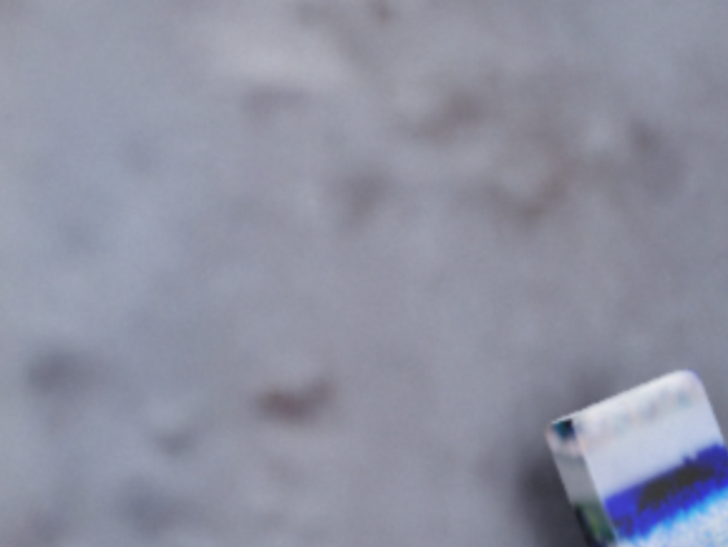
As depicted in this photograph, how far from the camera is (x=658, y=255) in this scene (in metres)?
0.185

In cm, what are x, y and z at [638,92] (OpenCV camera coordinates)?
(2.6, -1.7, 18.5)

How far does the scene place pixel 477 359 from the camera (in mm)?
173

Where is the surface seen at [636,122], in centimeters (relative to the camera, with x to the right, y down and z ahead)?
(2.6, -1.4, 18.5)

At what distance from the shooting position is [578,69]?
181 millimetres

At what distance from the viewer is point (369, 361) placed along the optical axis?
16.6cm

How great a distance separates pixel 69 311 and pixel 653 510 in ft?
0.178

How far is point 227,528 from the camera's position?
6.20 inches

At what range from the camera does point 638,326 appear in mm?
184

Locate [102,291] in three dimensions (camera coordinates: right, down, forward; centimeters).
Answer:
(-2.1, 0.1, 15.3)

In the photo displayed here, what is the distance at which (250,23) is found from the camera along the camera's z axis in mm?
162

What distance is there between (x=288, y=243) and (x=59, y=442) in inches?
1.05

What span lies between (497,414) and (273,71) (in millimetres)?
37

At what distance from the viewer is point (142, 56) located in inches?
6.14

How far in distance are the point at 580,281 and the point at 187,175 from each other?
0.137 feet

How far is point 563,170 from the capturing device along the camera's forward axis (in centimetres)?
18.0

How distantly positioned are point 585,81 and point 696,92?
0.046 feet
